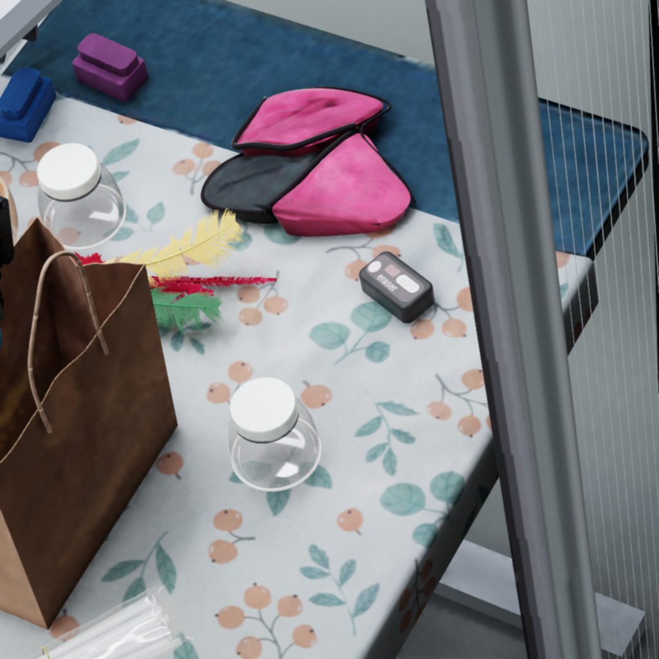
Depth difference? the blue toy brick at pixel x=29, y=105 vs. pixel x=27, y=461. Answer in meters.

0.43 metres

Judge whether the colourful feather toy at pixel x=196, y=297 lies more than 1.1 metres away from the camera. (yes/no)

Yes

Say the depth of the jar at pixel x=86, y=224. Answer in meters.

2.19 metres

